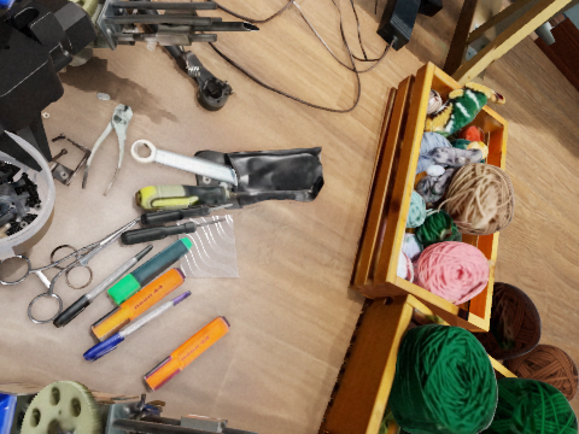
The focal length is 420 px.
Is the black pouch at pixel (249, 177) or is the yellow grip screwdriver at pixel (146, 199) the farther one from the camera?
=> the black pouch
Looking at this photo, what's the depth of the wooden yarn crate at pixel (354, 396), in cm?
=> 56.7 centimetres
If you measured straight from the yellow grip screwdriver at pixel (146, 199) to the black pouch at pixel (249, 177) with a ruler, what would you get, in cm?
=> 15.5 centimetres
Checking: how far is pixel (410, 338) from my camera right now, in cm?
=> 56.4 centimetres
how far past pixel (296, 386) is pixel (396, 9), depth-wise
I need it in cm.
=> 25.5 centimetres
